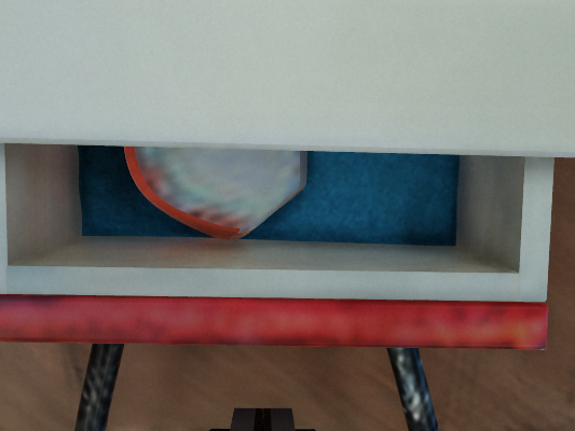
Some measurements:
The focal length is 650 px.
The real-world distance between the red drawer at [497, 248] and the point at [338, 342] is approximately 0.041m.
Measured from the camera, the red drawer at [497, 248] is 0.139m away.
The point at [223, 304] has a depth from the camera of 0.126m.
From the lens, the point at [488, 42] is about 0.107m away.
Between the point at [258, 214] and the point at [276, 344], the object deeper in the scene is the point at [258, 214].
Measured from the camera, the point at [338, 342] is 0.127m away.
Relative to the camera, the point at [109, 317] sits at a depth of 0.126m.
